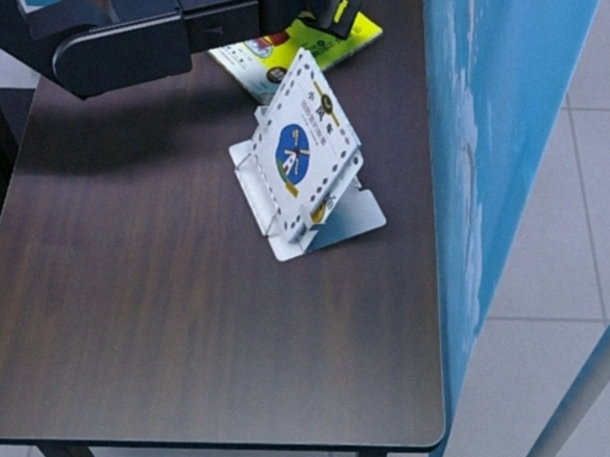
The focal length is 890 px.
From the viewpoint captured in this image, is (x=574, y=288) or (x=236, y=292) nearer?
(x=236, y=292)

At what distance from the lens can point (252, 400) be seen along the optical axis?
1.108 m

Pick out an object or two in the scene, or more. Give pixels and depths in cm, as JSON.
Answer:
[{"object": "white picture book", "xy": [303, 148], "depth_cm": 117.2}, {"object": "white reading stand", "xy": [347, 220], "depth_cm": 123.6}]

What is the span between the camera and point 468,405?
187.0 cm

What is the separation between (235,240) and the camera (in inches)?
48.16

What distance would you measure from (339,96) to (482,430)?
2.774 feet

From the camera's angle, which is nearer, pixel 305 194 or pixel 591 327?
pixel 305 194

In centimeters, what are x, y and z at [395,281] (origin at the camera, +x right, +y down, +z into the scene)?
(12.1, 7.0, 118.8)

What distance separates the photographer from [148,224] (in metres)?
1.239

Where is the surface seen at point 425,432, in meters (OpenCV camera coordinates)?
(0.145, 0.244, 1.084)

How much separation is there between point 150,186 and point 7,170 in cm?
63.4

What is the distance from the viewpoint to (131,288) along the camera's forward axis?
1.188m

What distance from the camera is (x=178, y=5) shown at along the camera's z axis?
1131 millimetres

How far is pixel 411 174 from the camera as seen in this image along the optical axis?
1277mm

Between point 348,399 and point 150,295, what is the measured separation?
0.293 m

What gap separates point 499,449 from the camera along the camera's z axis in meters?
1.823

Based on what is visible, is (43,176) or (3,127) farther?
(3,127)

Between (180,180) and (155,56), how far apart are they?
0.731 ft
